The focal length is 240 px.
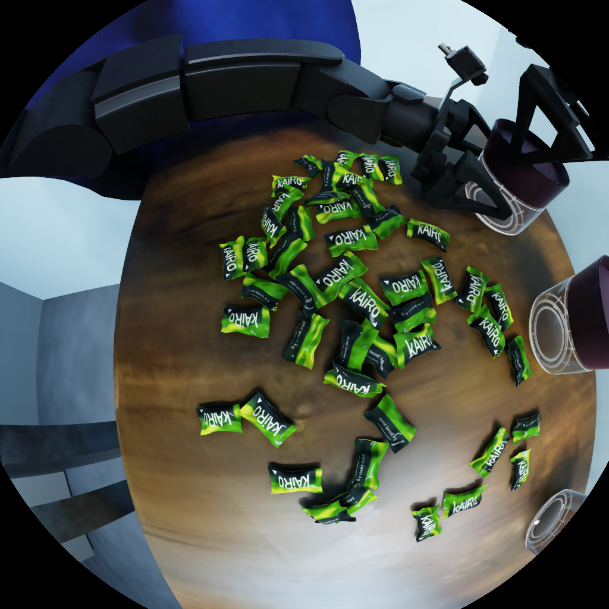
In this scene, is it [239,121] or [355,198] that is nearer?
[355,198]

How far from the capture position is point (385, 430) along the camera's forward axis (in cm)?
15.4

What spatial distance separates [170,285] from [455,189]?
0.295 metres

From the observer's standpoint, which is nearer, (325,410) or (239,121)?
(325,410)

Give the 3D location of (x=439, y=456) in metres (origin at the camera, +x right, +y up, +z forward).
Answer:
(0.115, -0.129, 0.148)

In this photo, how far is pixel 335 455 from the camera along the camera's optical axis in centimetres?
16.2

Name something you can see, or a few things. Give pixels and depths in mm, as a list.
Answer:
- green candy (319, 200): 208 mm

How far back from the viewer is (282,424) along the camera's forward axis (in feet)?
0.551

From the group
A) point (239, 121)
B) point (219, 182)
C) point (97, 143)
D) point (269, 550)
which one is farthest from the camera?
point (239, 121)

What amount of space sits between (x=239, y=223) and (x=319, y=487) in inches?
10.26

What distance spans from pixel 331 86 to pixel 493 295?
0.807 feet

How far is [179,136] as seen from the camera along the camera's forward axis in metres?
0.328

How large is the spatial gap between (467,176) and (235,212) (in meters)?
0.230

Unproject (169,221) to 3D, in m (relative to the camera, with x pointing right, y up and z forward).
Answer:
(-0.172, 0.106, 0.255)

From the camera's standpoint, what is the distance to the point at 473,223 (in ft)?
0.661

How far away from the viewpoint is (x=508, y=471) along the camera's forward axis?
0.126 meters

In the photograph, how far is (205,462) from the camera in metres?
0.171

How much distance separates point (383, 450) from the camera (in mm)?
152
